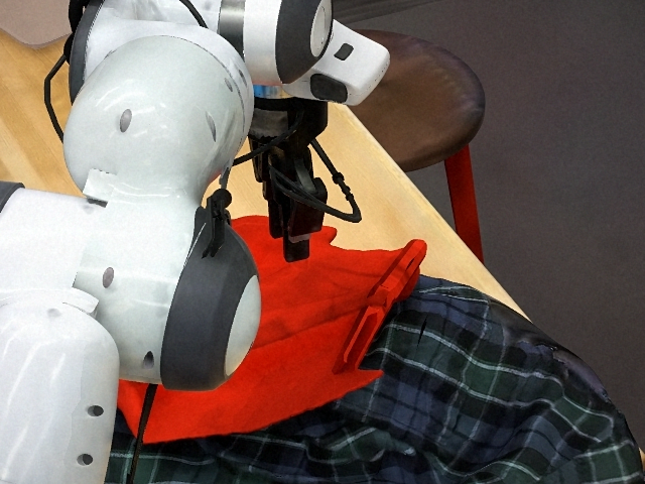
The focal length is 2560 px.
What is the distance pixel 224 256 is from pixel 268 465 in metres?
0.63

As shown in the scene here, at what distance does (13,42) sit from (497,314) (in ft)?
2.94

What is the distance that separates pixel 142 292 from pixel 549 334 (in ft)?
8.47

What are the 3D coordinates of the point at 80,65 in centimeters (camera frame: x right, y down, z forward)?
(-16.9, -12.4, 178.4)

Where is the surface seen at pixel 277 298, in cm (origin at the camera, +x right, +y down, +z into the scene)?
(-4.0, 5.0, 225.3)

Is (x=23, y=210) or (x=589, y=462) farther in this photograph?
(x=589, y=462)

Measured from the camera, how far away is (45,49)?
295.5 cm

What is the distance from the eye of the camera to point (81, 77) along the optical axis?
1784 millimetres

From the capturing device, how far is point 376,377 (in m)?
2.13

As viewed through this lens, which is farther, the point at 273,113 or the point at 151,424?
the point at 151,424

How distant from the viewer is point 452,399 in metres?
2.27

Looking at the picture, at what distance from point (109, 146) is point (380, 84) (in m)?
1.84

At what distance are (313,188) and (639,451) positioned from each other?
0.41 metres

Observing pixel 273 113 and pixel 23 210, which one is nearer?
pixel 23 210

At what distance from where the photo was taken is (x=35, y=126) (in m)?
2.82

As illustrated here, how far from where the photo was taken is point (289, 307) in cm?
224.0

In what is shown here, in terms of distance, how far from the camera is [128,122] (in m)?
1.63

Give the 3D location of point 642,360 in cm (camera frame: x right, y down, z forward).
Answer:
(51.0, 18.9, 407.2)

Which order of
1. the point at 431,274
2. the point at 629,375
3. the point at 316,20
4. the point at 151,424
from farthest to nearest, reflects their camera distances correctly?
1. the point at 629,375
2. the point at 431,274
3. the point at 151,424
4. the point at 316,20

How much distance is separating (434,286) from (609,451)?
0.22 m

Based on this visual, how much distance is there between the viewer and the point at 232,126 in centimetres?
169.3

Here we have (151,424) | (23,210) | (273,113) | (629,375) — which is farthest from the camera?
(629,375)

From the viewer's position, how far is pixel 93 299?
158.3 centimetres
